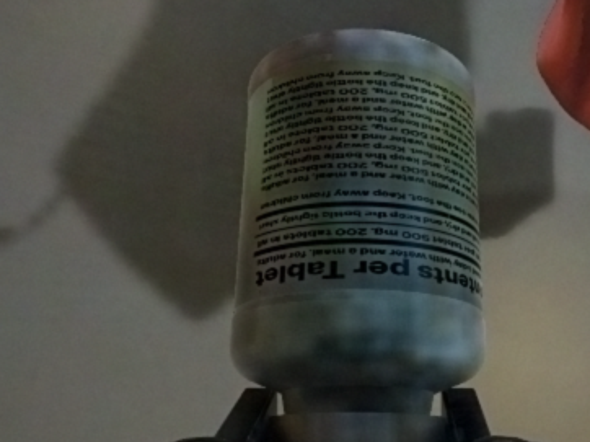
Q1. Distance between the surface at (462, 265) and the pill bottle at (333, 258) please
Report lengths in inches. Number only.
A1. 1.1

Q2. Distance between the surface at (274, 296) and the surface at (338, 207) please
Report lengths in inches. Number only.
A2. 0.8

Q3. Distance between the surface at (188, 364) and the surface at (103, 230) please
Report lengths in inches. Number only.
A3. 2.4

